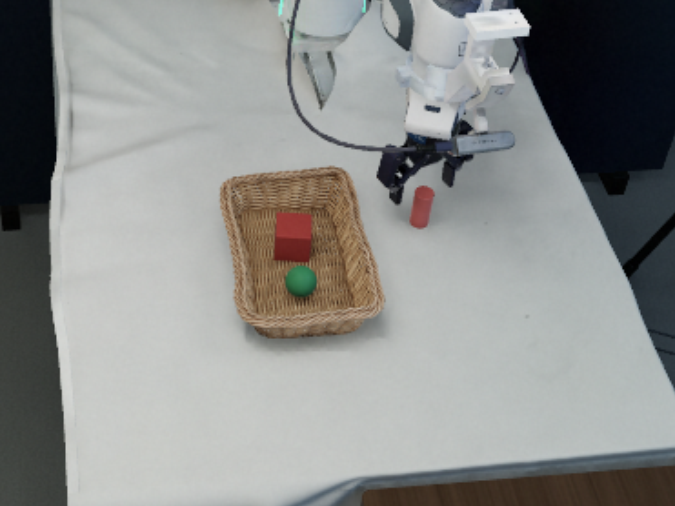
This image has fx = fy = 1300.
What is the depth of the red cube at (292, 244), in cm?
183.1
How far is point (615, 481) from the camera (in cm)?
165.8
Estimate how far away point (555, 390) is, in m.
1.724
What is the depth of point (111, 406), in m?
1.641
